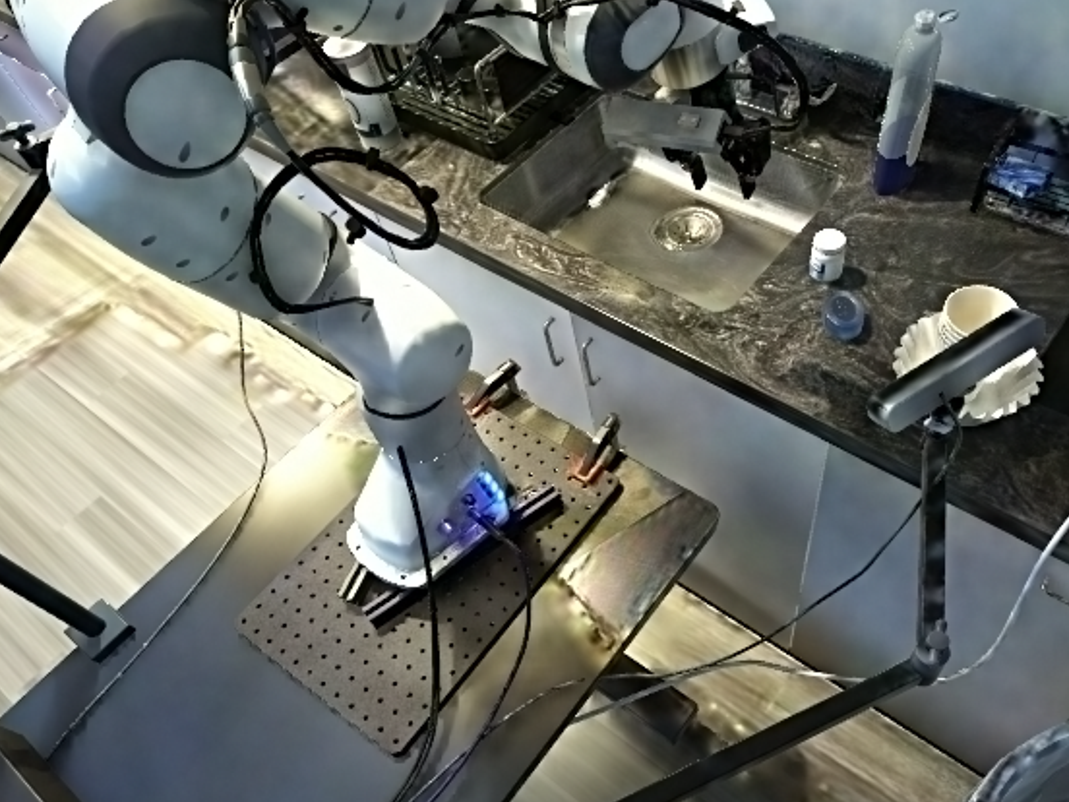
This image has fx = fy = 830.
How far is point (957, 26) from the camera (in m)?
1.26
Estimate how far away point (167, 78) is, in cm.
46.7
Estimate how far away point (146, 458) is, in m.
2.27
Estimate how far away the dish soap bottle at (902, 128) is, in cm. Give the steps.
True size ≈ 23.8 cm
Edges: (889, 195), (922, 31)
Size in pixels = √((922 - 889)² + (195 - 31)²) = 167 px
Distance = focal length · true size / size in pixels = 830 · 23.8 / 167 = 118.3 cm
